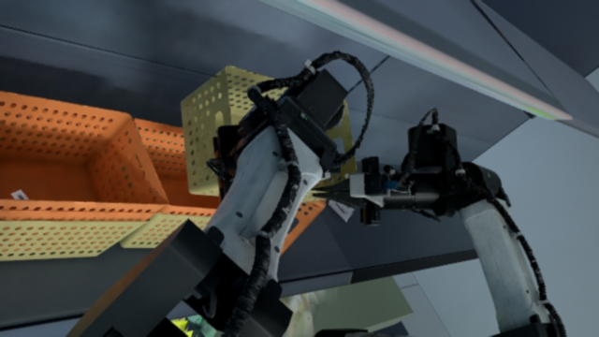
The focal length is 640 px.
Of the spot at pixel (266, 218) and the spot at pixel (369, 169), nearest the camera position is the spot at pixel (266, 218).
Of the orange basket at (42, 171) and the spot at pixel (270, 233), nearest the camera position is the spot at pixel (270, 233).
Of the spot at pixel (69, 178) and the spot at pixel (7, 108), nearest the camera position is the spot at pixel (7, 108).
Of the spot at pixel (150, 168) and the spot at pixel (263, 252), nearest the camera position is the spot at pixel (263, 252).
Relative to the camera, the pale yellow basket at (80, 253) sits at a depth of ninety-three centimetres.
